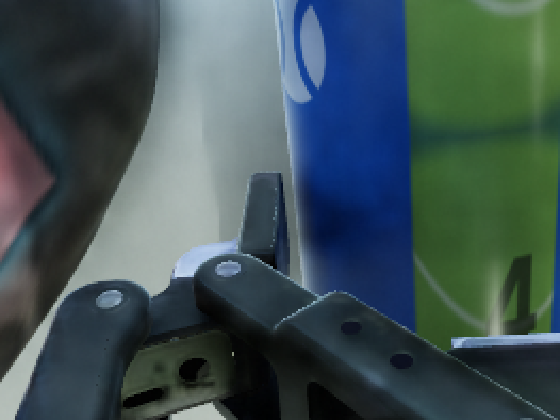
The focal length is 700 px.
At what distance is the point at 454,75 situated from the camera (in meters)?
0.118

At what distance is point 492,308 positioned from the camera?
140mm

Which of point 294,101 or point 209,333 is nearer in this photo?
point 209,333

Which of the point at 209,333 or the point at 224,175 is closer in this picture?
the point at 209,333

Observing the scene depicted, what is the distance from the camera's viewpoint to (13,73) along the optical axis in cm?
16.3

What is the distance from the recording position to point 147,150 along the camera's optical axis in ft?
0.676

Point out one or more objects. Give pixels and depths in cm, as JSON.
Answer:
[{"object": "blue cylindrical container", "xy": [482, 205], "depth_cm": 12.9}]

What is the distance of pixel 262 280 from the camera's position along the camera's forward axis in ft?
0.370

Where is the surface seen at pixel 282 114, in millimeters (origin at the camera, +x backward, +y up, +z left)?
(-199, 27, -1)

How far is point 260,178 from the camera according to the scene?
15.2 cm

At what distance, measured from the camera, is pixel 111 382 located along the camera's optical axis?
97 mm

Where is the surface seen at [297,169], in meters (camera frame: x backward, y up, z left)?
(-0.153, 0.009, -0.004)

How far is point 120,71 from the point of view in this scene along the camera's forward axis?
0.582 ft

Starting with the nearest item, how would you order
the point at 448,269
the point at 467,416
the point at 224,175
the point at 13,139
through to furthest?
the point at 467,416 < the point at 448,269 < the point at 13,139 < the point at 224,175

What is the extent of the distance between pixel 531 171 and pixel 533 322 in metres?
0.034

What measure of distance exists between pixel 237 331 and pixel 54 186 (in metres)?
0.086

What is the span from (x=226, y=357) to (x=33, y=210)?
77mm

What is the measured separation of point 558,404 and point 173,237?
0.487 ft
